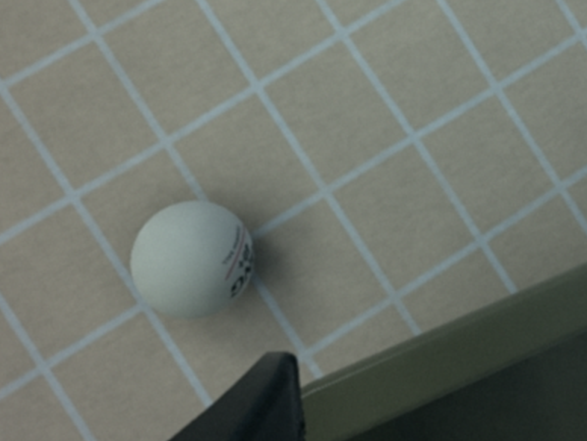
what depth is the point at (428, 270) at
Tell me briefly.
I'd estimate 24.9 cm.
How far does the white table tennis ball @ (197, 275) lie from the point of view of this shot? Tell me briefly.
About 21.7 cm from the camera.
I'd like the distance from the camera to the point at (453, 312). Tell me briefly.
25.0 cm.
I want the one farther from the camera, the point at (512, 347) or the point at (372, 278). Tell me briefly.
The point at (372, 278) is further.
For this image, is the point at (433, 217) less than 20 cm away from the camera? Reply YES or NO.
NO
